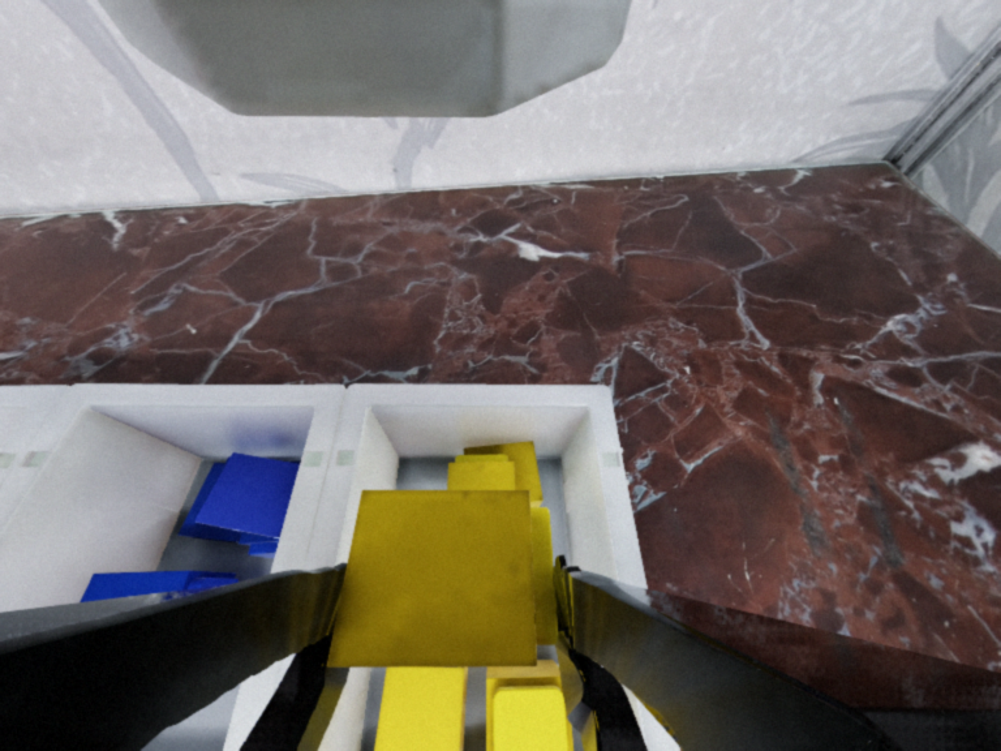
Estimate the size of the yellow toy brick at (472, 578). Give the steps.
Actual size ≈ 4.3 cm
Edges: (344, 578), (553, 578)
Size in pixels = 553 − 344 = 209 px
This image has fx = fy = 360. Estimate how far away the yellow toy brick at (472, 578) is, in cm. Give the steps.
Depth = focal length × actual size ÷ size in pixels = 360 × 4.3 ÷ 209 = 7.4 cm
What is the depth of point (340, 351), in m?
0.267
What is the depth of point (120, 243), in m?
0.321
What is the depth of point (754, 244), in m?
0.337
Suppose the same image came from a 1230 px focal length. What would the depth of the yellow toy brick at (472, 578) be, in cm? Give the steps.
Depth = focal length × actual size ÷ size in pixels = 1230 × 4.3 ÷ 209 = 25.3 cm
